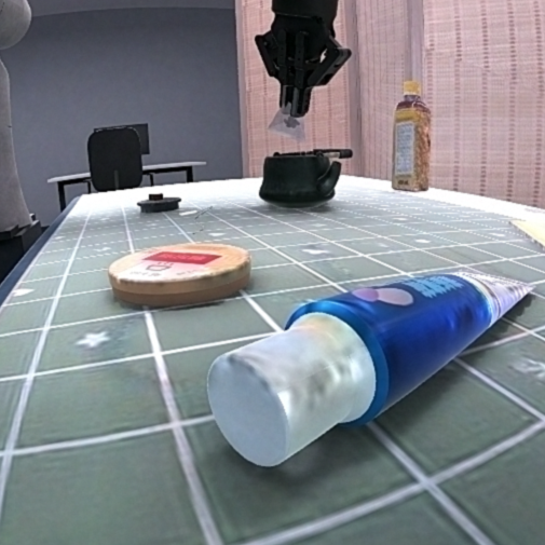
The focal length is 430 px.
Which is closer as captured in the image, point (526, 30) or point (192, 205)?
point (192, 205)

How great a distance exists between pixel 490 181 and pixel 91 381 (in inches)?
39.95

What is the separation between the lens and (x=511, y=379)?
0.129m

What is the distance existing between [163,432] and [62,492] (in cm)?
3.3

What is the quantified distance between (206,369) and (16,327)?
0.359ft

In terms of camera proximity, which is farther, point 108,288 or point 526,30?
point 526,30

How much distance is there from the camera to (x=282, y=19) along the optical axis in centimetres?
44.9

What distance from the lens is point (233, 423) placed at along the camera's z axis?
0.093 meters

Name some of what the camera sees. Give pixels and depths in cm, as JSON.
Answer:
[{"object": "brown bottle", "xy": [413, 164], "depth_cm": 71.2}, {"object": "tea bag", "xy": [290, 123], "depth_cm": 50.7}, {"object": "round tin", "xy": [203, 273], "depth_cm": 20.6}, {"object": "black teapot", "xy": [290, 172], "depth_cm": 49.1}]

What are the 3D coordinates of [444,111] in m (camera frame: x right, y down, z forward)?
(0.417, -0.398, 0.949)

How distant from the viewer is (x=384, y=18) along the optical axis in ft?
3.576

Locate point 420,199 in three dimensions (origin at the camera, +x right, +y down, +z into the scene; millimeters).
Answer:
(227, -115, 633)

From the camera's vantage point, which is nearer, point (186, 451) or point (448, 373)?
point (186, 451)

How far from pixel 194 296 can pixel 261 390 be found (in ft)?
0.416

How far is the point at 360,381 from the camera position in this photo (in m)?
0.096

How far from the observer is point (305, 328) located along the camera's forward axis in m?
0.101

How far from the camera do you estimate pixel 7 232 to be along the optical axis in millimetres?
453

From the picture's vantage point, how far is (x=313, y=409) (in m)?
0.085
